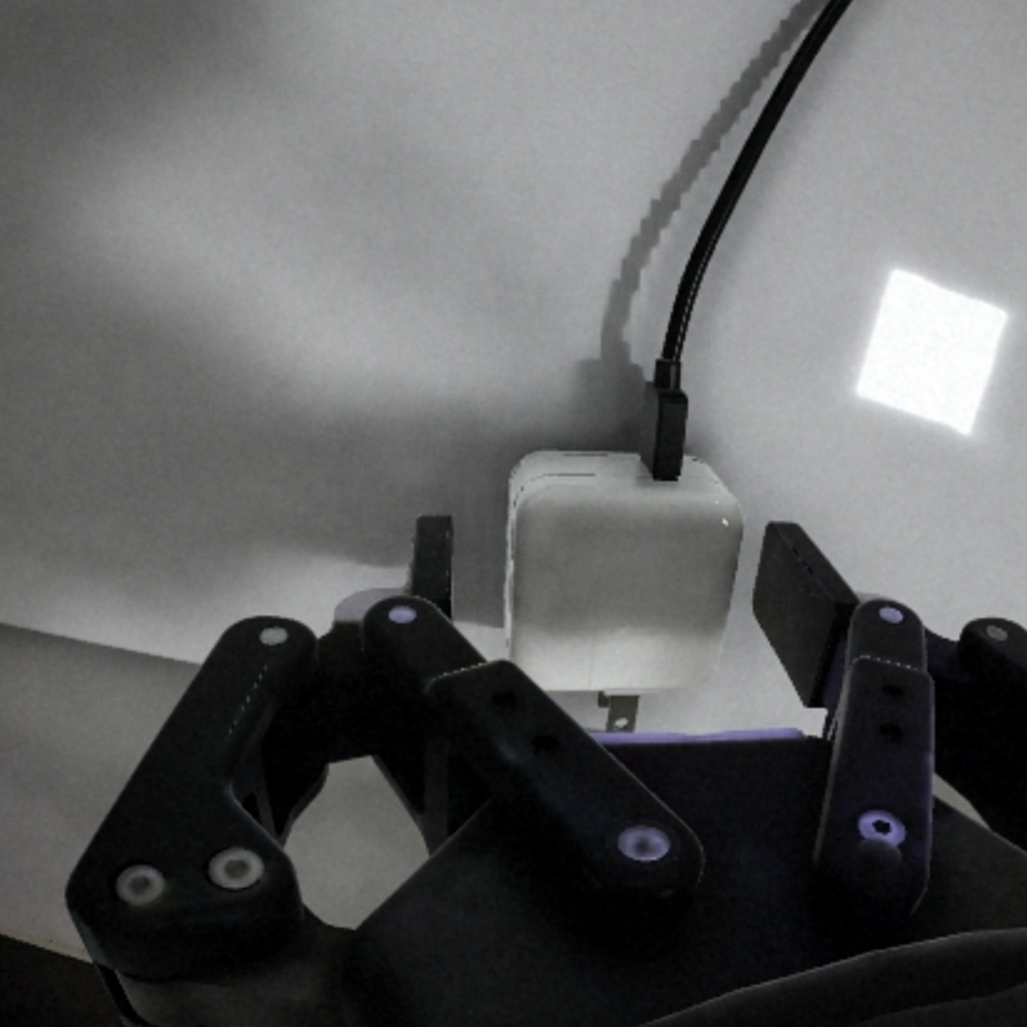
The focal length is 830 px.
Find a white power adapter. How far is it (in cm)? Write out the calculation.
Location: (656, 567)
Edge pixels: (504, 586), (730, 598)
Size in the image = √((730 - 504)² + (598 - 586)²) = 226 px
True size ≈ 4.5 cm
Distance = focal length · true size / size in the image = 830 · 4.5 / 226 = 16.5 cm
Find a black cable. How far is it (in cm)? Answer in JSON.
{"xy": [744, 173], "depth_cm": 13.6}
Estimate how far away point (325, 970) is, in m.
0.075
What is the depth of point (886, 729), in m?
0.089
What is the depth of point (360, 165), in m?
0.147
